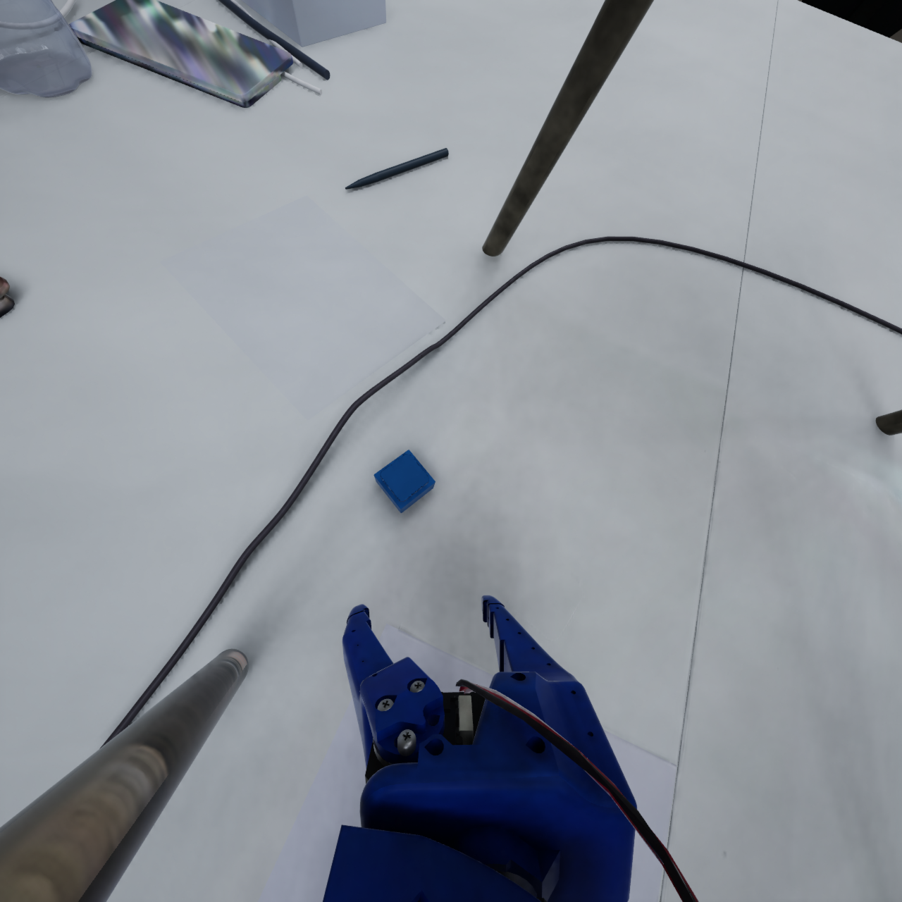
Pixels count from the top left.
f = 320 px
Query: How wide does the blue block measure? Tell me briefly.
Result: The blue block has a width of 33 mm.
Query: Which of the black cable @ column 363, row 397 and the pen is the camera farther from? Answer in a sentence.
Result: As for the black cable @ column 363, row 397 and the pen, the farther away is the pen.
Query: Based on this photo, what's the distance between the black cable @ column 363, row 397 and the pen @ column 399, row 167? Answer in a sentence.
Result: A string stretched from the black cable @ column 363, row 397 to the pen @ column 399, row 167 would measure 309 mm.
